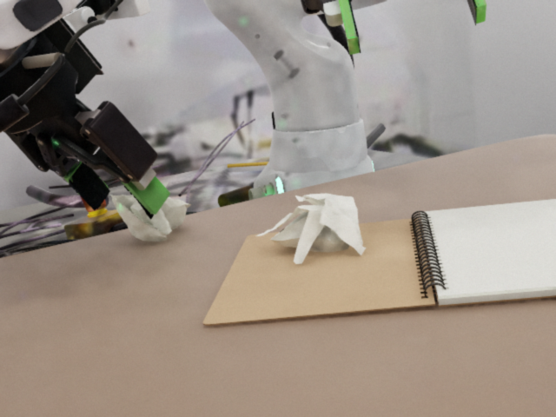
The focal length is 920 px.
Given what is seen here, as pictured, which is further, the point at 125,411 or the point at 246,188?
the point at 246,188

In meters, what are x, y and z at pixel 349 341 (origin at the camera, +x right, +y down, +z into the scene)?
(0.039, 0.073, 0.499)

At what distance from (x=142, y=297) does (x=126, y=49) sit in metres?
2.142

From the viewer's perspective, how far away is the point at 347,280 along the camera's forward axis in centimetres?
59.8

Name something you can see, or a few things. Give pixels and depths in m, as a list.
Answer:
- crumpled paper (318, 222): 0.656 m

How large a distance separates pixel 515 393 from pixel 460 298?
0.396ft

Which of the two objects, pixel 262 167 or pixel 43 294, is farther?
pixel 262 167

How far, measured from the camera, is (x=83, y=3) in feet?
2.376

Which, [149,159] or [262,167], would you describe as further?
[262,167]

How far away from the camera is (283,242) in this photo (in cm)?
68.0

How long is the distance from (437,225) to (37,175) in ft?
6.828

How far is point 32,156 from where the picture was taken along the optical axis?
0.777m

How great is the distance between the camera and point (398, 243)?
667 mm

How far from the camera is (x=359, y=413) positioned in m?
0.412

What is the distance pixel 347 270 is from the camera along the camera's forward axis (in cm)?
61.8

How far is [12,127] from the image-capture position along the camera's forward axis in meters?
0.683

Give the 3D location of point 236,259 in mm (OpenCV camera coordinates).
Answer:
(-31, 38, 683)

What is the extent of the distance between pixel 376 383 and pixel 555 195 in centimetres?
38.2
